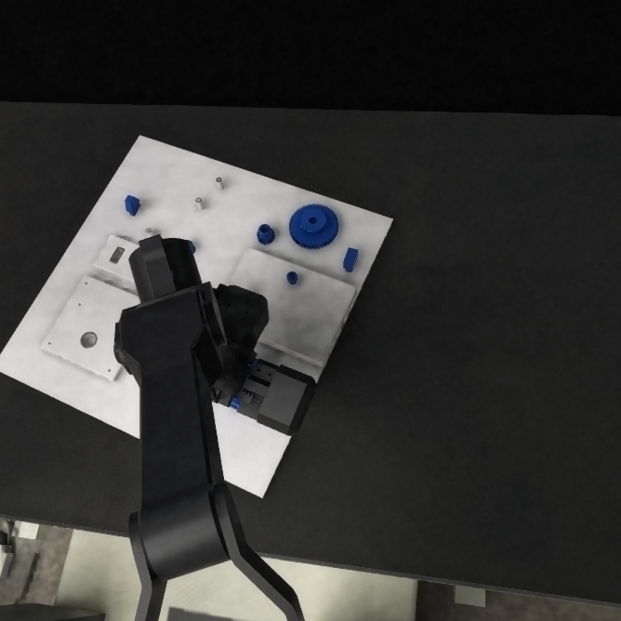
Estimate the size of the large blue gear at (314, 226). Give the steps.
Real size ≈ 6.2 cm
Edges: (289, 226), (338, 226)
Size in pixels = 338 - 289 = 49 px
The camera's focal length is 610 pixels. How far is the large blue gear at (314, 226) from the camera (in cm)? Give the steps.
Distance = focal length · real size / size in pixels = 610 · 6.2 / 49 = 77.2 cm
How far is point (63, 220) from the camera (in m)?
0.845
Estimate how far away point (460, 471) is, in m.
0.663
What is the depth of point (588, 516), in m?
0.632
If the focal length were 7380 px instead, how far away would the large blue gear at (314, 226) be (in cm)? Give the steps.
Distance = focal length · real size / size in pixels = 7380 · 6.2 / 49 = 933.8 cm
